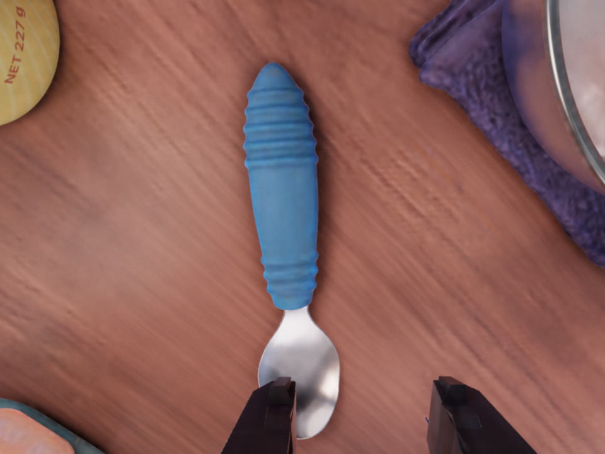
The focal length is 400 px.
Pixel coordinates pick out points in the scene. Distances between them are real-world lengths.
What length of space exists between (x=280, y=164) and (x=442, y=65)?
5.7 centimetres

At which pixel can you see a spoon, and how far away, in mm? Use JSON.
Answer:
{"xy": [280, 231], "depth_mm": 130}

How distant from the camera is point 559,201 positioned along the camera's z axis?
0.417 ft

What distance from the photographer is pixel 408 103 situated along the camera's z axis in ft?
0.44

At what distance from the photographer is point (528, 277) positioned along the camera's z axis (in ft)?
0.48

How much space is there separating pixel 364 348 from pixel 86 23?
0.491ft

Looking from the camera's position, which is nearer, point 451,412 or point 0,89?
point 451,412

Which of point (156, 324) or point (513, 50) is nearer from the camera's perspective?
point (513, 50)

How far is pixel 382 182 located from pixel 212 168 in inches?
2.38

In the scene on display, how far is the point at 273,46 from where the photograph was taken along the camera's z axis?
13.2 centimetres

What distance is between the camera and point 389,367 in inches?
6.28

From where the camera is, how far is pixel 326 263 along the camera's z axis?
15.0 cm

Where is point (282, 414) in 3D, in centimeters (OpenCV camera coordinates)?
(-0.5, 4.5, 9.7)

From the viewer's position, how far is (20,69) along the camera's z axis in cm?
12.2

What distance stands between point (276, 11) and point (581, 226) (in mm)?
122

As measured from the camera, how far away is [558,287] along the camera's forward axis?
0.15 m

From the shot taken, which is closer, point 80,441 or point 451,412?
point 451,412

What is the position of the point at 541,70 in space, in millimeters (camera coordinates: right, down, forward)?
(51, -33, 83)
